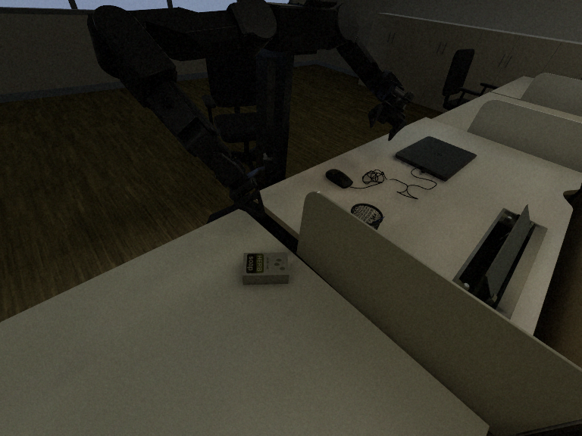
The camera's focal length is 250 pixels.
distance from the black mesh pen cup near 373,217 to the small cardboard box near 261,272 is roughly 14.0 in
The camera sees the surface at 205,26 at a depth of 24.6 in.
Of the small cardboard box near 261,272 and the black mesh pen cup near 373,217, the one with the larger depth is the black mesh pen cup.
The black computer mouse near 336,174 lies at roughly 37.1 in from the camera.
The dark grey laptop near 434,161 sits 43.5 in from the camera.
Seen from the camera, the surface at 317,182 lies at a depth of 37.3 in.
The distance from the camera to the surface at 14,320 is 21.1 in.
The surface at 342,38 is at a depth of 36.5 in.
